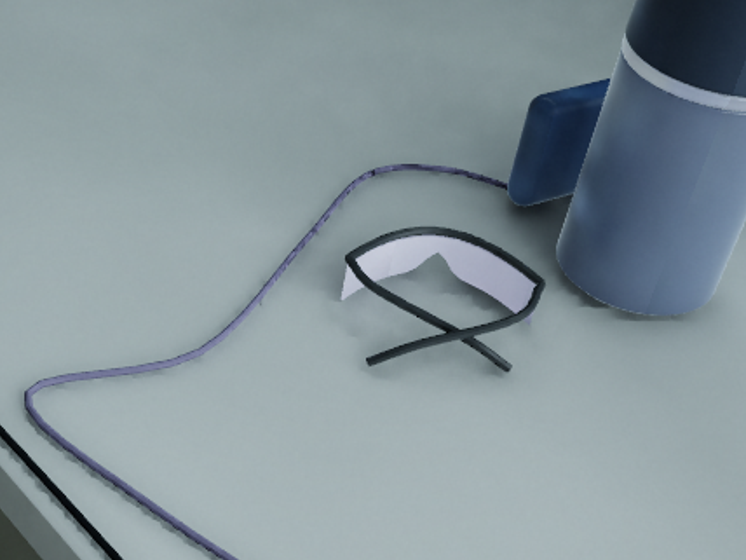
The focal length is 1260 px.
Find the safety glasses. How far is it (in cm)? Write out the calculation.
Pixel: (509, 273)
Edge pixels: (342, 293), (538, 303)
Span in pixels = √((538 - 342)² + (303 - 293)²) = 196 px
True span ≈ 8.5 cm
Distance from the camera = focal length · true span / span in pixels = 1260 · 8.5 / 196 = 54.6 cm
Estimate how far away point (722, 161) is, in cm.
51.6
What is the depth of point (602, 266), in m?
0.563
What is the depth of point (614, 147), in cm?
53.8
